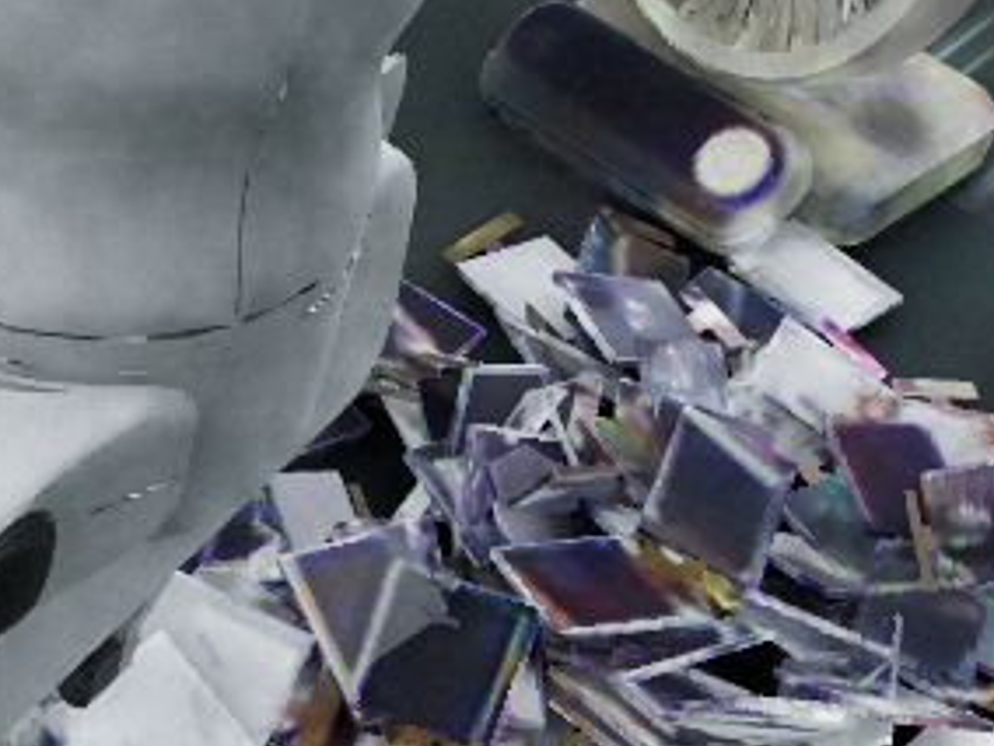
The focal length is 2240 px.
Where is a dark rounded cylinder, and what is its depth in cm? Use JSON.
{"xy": [673, 155], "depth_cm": 69.9}
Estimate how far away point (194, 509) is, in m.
0.333
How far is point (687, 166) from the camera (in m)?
0.696
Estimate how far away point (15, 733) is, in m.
0.502
